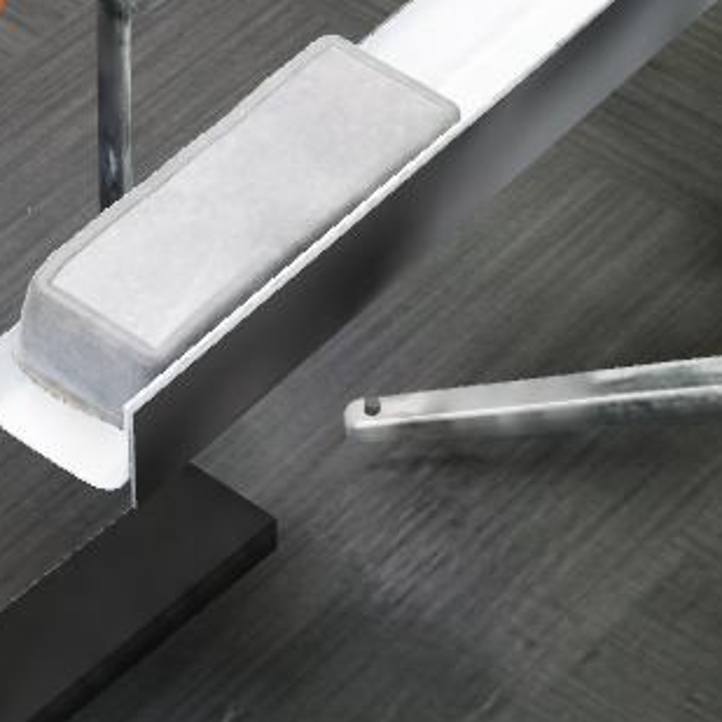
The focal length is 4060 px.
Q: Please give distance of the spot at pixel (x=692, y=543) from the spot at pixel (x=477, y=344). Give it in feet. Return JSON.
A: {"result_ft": 0.7}
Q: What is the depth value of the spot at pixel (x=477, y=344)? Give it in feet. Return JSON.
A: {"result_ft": 8.4}
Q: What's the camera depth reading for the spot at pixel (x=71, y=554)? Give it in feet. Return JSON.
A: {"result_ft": 7.7}
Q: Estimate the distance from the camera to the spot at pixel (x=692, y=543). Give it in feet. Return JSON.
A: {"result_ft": 8.1}
